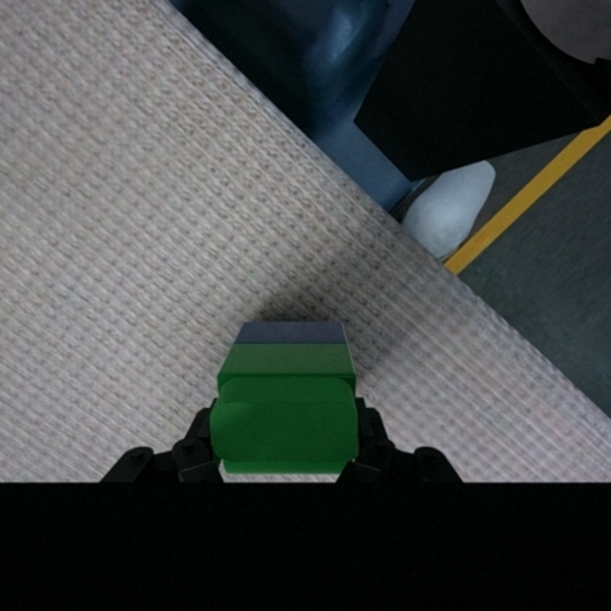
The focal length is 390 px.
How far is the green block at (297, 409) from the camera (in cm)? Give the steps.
True span ≈ 5.7 cm
Opposite edges: (213, 409), (356, 409)
Apparent span = 356 - 213 = 143 px
Depth = focal length · true span / apparent span = 390 · 5.7 / 143 = 15.5 cm
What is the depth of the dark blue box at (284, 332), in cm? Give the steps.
True span ≈ 6.2 cm
Opposite edges: (238, 332), (344, 332)
Apparent span = 344 - 238 = 106 px
Depth = focal length · true span / apparent span = 390 · 6.2 / 106 = 22.8 cm
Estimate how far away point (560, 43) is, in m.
0.215
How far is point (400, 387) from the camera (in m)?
0.275
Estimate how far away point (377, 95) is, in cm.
47.1
